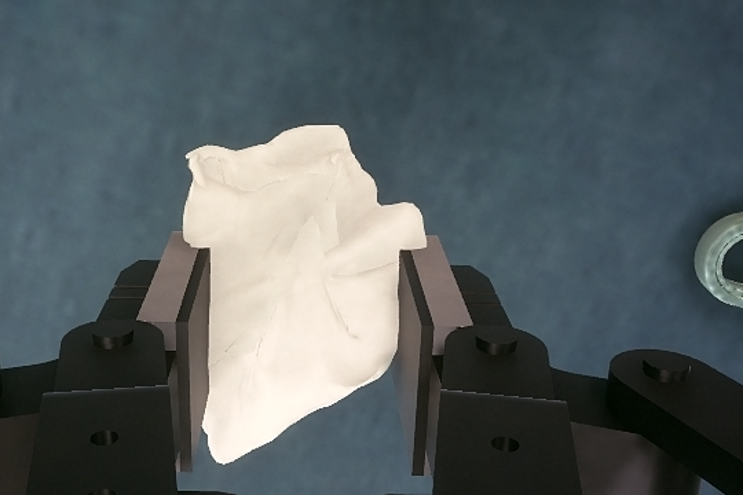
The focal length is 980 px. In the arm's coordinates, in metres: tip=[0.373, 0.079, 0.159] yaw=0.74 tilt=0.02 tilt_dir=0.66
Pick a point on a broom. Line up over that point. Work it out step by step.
Broom: pixel (712, 270)
Going straight down, the gripper lands at: (297, 189)
Gap right in the image ≈ 0.090 m
Gap up in the image ≈ -0.014 m
Image right, in the arm's axes = (cos(yaw), sin(yaw)) = (cos(0.74), sin(0.74)) = (0.738, 0.674)
Image up, in the arm's axes = (-sin(yaw), cos(yaw)) = (-0.674, 0.738)
Move = gap right × image right + gap up × image up = 0.090 × (0.738, 0.674) + (-0.014) × (-0.674, 0.738) = (0.076, 0.050) m
Goal = tip + move = (0.373, 0.079) + (0.076, 0.050) = (0.449, 0.129) m
Length of the move = √(0.076² + 0.050²) = 0.091 m
Lined up already (within 0.02 m)? 0.091 ≥ 0.02, so no
